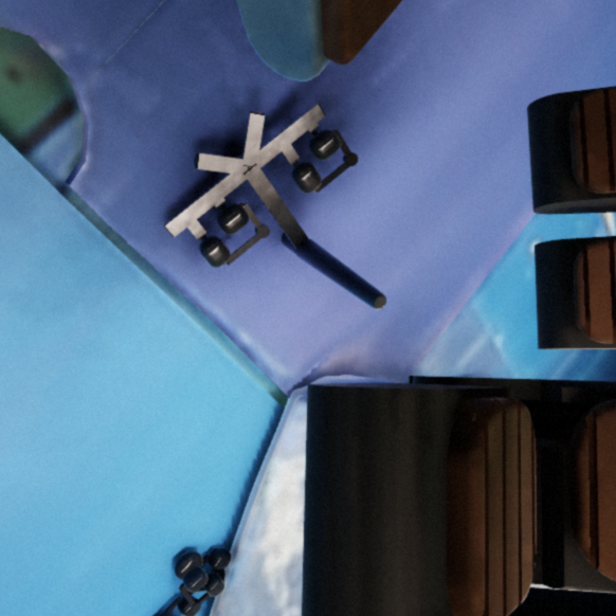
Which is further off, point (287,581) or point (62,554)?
point (287,581)
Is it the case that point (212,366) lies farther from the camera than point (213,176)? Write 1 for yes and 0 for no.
1
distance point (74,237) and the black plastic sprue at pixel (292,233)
approximately 5.3 cm
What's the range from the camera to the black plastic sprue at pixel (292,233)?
approximately 16.7 cm
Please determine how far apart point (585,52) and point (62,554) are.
approximately 23.7 cm
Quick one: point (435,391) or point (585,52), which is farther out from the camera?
point (585,52)
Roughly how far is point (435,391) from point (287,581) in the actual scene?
approximately 18.9 cm
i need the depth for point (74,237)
approximately 15.0 cm
